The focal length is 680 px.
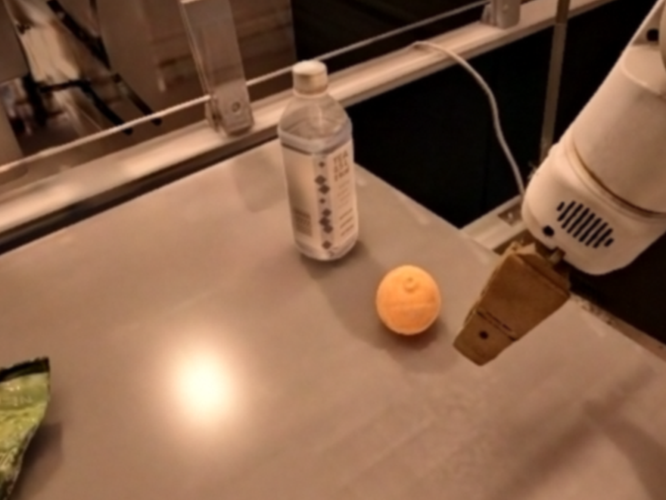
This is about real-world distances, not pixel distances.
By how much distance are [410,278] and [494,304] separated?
0.158 m

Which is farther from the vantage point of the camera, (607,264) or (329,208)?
(329,208)

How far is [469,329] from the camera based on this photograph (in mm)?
445

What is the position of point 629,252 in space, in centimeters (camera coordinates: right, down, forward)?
(16.8, 0.2, 37.0)

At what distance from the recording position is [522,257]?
1.332 ft

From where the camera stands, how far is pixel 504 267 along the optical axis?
1.353ft

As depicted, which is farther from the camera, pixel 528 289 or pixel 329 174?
pixel 329 174

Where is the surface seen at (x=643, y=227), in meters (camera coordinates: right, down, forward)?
(0.169, -0.012, 0.356)

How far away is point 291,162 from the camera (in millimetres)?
626

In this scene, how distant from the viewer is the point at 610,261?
1.231ft

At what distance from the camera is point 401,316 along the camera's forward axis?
57.6 centimetres

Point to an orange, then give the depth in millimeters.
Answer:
(413, 295), 573 millimeters

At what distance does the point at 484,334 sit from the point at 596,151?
0.147m

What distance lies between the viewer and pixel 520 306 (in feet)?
1.369

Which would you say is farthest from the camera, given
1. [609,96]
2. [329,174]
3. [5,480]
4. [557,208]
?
[329,174]

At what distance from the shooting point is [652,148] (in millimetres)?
323

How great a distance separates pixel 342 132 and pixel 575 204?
0.285 metres

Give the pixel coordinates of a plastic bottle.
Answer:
(305,143)

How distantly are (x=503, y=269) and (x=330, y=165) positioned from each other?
0.245 meters
